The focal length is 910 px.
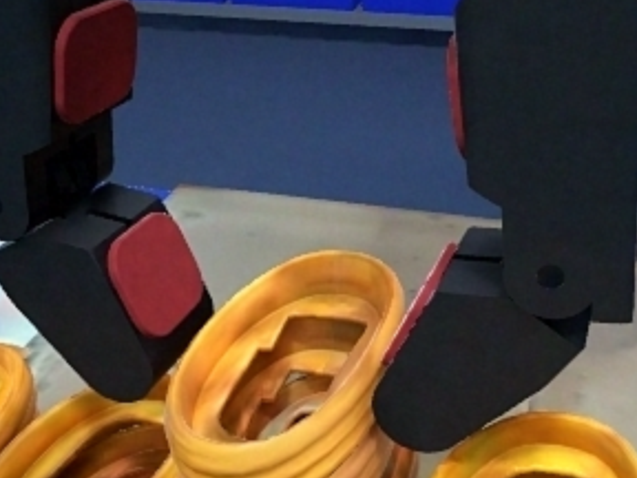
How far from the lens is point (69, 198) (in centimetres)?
25.6

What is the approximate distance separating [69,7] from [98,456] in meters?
0.15

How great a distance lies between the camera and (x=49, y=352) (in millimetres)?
452

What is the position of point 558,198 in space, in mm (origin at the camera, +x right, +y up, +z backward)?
(50, 8, -187)

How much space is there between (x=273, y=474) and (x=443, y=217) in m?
0.34

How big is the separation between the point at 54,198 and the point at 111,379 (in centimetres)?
5.2

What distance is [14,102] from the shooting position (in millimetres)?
226

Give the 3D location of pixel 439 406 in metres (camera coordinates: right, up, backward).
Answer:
(0.030, -0.042, -0.222)

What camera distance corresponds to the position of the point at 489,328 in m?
0.21

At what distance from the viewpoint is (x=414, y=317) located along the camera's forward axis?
0.22 metres

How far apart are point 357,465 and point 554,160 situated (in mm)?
98

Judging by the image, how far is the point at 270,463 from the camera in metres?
0.22

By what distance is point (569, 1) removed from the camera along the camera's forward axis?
171mm

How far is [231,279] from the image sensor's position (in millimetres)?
498

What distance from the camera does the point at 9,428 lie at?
0.968 feet

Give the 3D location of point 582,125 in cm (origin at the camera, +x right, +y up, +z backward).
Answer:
(5.2, 2.2, -18.0)

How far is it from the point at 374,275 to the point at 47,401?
211 millimetres
